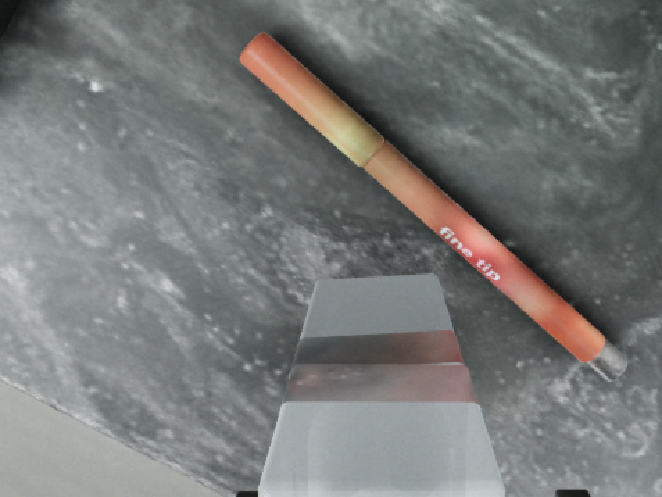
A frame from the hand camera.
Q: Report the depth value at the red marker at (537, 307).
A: That's 28.0 cm.
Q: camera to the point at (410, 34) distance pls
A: Estimated at 27.4 cm.
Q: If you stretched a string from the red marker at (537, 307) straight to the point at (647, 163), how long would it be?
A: They're about 6.6 cm apart.
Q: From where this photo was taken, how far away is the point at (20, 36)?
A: It's roughly 28.2 cm from the lens.
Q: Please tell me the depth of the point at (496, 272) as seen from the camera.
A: Roughly 27.8 cm from the viewpoint.
